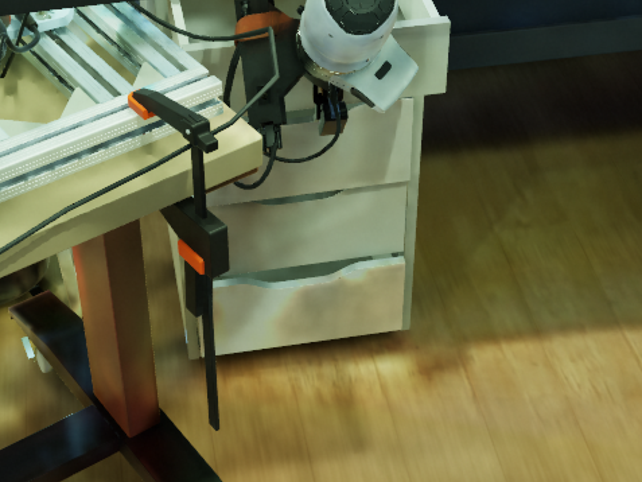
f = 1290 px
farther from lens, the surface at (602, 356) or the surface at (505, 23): The surface at (505, 23).
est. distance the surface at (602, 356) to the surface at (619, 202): 0.40 meters.
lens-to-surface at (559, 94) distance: 2.61 meters.
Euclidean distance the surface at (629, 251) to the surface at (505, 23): 0.62 meters.
